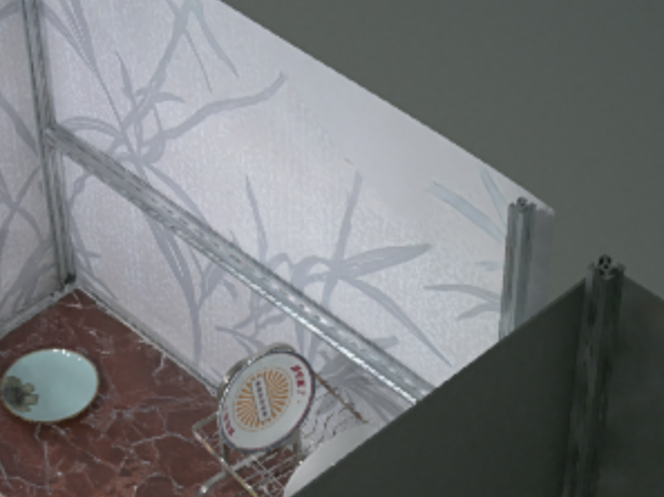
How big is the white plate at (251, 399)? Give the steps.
Real size: about 20.4 cm
Edge pixels: (226, 442), (308, 360)
Size in pixels = sqrt((308 - 226)^2 + (442 - 360)^2) = 116 px
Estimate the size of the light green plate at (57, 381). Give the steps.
Real size: about 19.6 cm
Edge pixels: (0, 386), (97, 386)
Size in pixels = 97 - 0 = 97 px
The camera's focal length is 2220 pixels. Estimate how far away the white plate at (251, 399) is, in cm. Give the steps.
Distance = focal length * real size / size in pixels = 2220 * 20.4 / 116 = 390.4 cm
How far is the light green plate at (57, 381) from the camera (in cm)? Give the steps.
Distance = focal length * real size / size in pixels = 2220 * 19.6 / 97 = 448.6 cm
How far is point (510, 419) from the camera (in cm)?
334.1
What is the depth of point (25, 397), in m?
4.423
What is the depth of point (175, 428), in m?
4.346
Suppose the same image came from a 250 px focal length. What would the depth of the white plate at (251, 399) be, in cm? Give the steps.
Distance = focal length * real size / size in pixels = 250 * 20.4 / 116 = 44.0 cm
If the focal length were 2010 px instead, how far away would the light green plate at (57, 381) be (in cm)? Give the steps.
Distance = focal length * real size / size in pixels = 2010 * 19.6 / 97 = 406.1 cm
